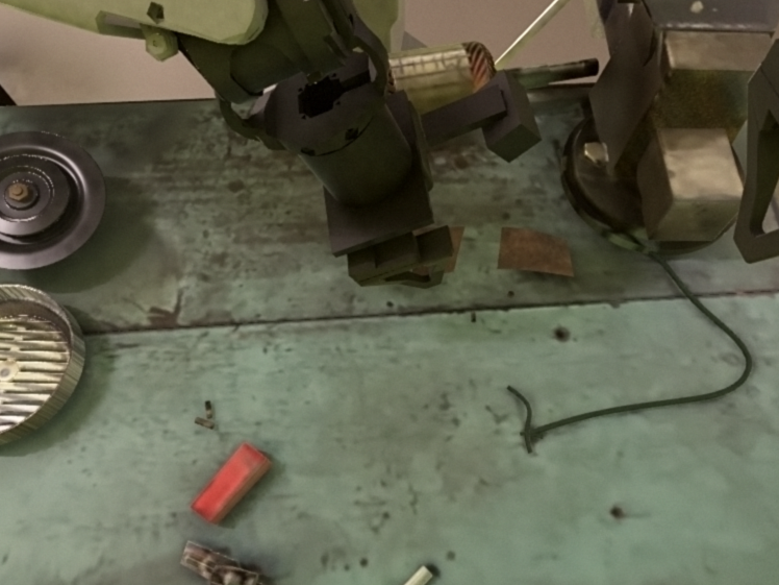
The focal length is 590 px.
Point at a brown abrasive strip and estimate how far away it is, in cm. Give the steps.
Position in the image: (519, 246)
Endpoints: (500, 247), (569, 254)
Size in the image = sqrt((569 - 500)^2 + (254 - 247)^2) = 69 px
Real size: about 5.7 cm
Distance = focal length * real size / size in the image = 590 * 5.7 / 69 = 48.7 cm
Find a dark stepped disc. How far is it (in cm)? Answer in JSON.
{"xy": [22, 215], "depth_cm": 43.2}
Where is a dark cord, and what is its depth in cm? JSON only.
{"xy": [714, 319], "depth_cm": 46.1}
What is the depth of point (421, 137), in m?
0.396
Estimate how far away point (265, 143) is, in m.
0.312
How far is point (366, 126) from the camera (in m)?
0.309
